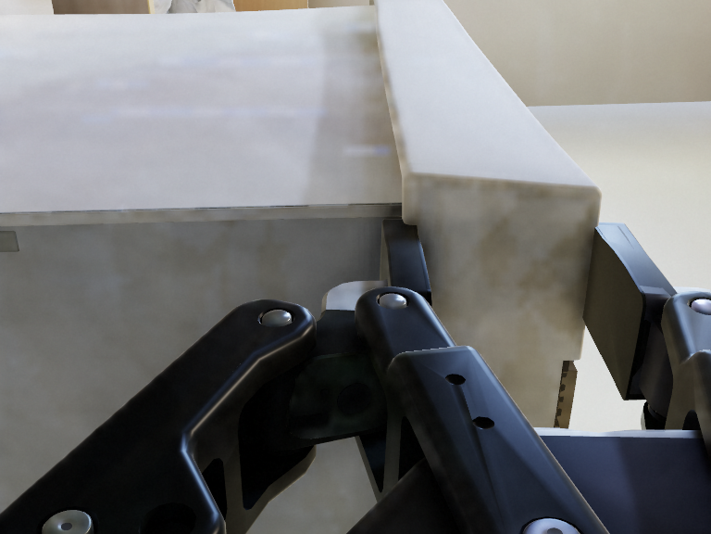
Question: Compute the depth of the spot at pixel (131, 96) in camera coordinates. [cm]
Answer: 25

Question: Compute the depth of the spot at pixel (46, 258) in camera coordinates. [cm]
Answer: 18

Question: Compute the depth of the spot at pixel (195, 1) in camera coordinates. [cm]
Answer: 194

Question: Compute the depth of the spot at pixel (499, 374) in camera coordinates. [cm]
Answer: 18

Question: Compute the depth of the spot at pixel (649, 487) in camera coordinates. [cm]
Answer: 9

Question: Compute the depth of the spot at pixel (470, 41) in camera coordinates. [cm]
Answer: 33

